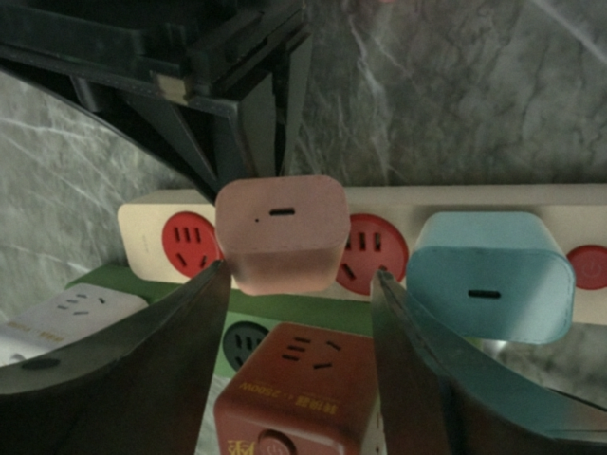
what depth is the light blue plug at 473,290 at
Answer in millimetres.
114 mm
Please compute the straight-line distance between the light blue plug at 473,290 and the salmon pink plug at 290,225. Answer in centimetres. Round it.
6 cm
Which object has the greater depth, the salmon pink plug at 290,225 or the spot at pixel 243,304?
the spot at pixel 243,304
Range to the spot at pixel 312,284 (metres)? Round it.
0.15 m
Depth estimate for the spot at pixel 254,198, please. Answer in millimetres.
131 mm
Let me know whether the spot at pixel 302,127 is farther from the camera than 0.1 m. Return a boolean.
true
